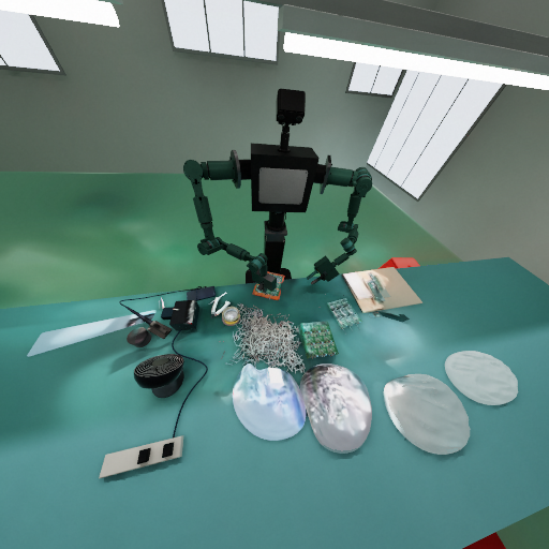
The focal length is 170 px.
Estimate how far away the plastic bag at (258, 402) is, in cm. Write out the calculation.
Physical size: about 32.2 cm
Edge pixels: (232, 402), (304, 402)
Size in the image = 304 - 232 = 72 px
Depth = focal length * physical size / size in the image = 170 * 32.2 / 72 = 76.0 cm
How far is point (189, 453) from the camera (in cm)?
67.4
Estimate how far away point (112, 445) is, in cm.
67.0
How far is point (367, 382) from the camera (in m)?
0.882
